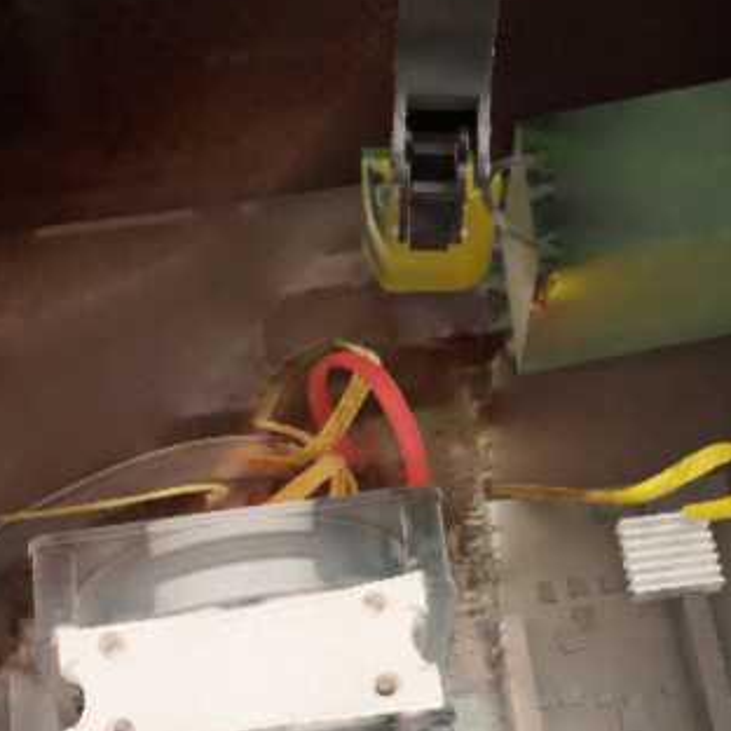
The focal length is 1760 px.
the spot at x=10, y=668 z distance from camera: 564 millimetres
the red cable at x=420, y=474 depth value: 540 millimetres
the spot at x=509, y=5 observed depth: 592 millimetres
larger camera distance the spot at x=10, y=711 or the spot at x=113, y=568: the spot at x=10, y=711
farther one between the spot at x=399, y=516 and the spot at x=593, y=263: the spot at x=593, y=263
range to the spot at x=219, y=141: 630 millimetres
